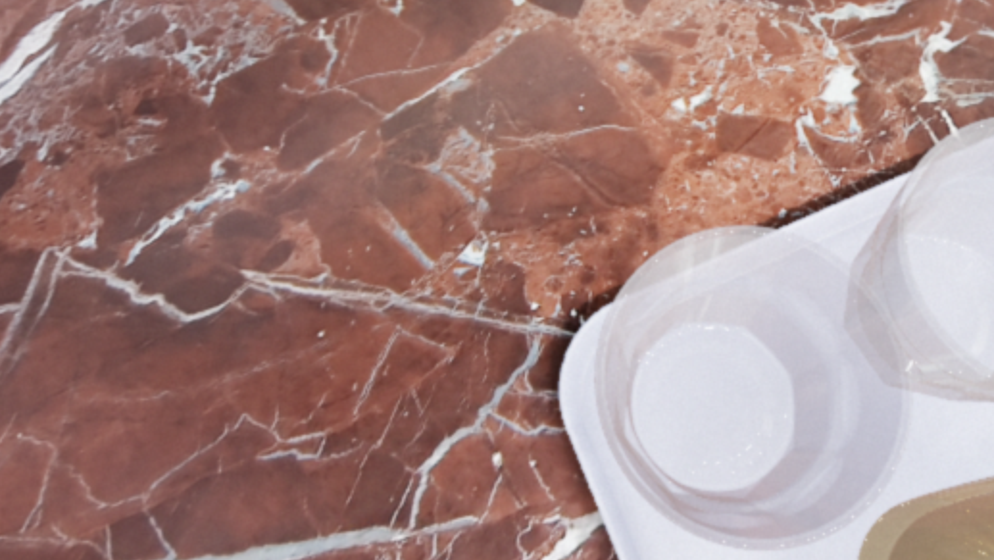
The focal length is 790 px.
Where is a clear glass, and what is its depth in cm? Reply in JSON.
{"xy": [766, 381], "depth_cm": 28.7}
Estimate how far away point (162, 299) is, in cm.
31.1
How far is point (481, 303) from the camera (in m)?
0.31
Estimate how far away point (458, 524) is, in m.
0.28
